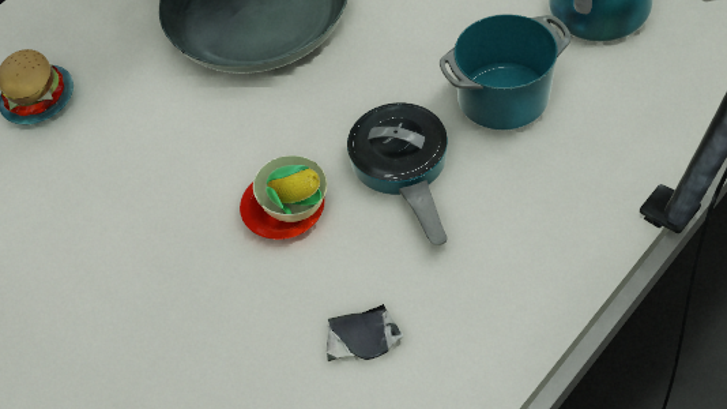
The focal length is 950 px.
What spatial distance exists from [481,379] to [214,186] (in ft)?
1.269

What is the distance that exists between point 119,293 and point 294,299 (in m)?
0.196

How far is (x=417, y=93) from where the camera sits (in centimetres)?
115.6

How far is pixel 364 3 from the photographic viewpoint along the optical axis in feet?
4.119

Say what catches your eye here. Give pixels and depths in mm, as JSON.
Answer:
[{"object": "teal frying pan", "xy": [415, 199], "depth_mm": 1039}, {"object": "toy food", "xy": [294, 180], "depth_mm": 1018}, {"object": "teal pot", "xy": [497, 74], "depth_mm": 1159}, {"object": "toy hamburger", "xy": [30, 70], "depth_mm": 1154}, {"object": "teal kettle", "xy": [613, 11], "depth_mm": 1139}]

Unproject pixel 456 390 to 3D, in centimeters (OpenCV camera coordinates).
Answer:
(9.1, 18.1, 93.0)

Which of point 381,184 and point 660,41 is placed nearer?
point 381,184

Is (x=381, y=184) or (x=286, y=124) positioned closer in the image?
(x=381, y=184)

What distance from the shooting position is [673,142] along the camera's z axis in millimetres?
1078

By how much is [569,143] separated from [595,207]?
0.091 meters

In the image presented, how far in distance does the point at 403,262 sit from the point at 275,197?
0.155 meters

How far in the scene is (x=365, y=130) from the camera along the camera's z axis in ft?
3.564

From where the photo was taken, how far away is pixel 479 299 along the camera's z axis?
3.235ft

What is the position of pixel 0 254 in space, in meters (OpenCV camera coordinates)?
(-0.417, 0.057, 1.077)

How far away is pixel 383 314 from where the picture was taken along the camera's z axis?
3.212 feet

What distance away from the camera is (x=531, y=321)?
96.6 cm

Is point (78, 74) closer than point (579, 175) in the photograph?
No

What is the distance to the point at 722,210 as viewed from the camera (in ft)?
6.204
